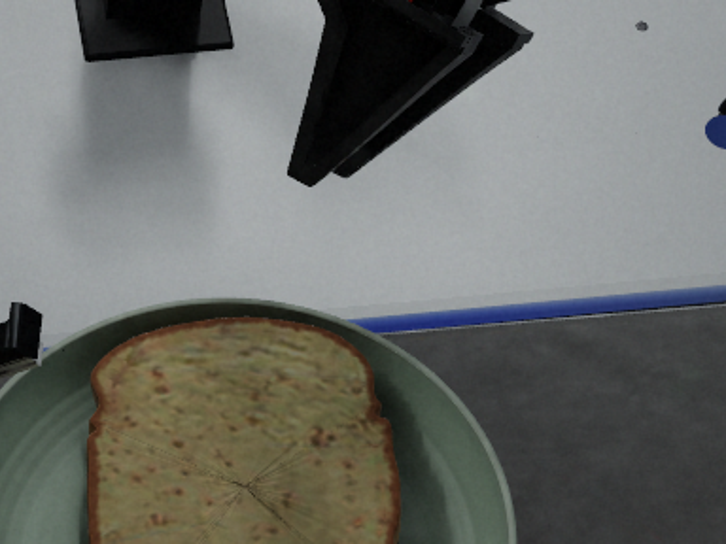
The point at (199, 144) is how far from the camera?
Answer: 1.2 meters
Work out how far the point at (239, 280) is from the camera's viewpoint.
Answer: 1.2 meters
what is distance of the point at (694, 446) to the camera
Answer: 1.1 meters
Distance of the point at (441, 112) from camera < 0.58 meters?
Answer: no
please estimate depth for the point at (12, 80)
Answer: 1.2 meters
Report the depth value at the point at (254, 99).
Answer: 1.2 meters
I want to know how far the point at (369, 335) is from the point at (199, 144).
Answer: 0.2 meters
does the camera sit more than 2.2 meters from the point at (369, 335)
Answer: no
